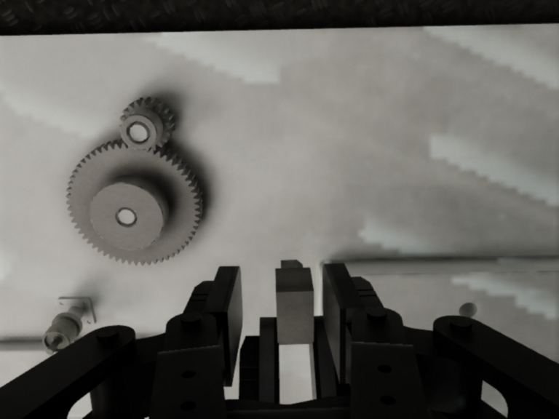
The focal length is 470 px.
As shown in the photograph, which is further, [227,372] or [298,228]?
[298,228]

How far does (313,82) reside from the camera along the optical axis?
207 mm

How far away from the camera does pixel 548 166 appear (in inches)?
8.75

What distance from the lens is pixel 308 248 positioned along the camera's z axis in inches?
9.45

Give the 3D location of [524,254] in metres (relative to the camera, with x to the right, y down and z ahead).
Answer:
(0.125, 0.023, 0.241)

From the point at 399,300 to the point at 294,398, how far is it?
0.095m

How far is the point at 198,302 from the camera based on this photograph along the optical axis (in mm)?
137

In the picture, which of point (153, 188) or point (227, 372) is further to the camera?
point (153, 188)

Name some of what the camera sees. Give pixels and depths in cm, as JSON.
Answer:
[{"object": "large gray gear", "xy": [161, 185], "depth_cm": 21.6}, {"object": "small gray gear", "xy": [151, 116], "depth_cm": 19.6}, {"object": "gray rectangular block", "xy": [292, 313], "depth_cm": 15.6}]

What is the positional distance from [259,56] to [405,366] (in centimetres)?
15.4

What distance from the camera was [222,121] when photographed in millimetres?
214

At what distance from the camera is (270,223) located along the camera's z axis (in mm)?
235

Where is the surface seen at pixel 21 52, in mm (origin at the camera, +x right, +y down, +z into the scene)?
(-111, -68, 202)

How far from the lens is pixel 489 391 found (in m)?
0.260

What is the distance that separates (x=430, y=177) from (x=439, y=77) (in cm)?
4.6

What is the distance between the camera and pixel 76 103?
21.1 cm

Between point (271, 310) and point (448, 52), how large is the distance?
6.07 inches

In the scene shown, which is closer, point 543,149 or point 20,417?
point 20,417
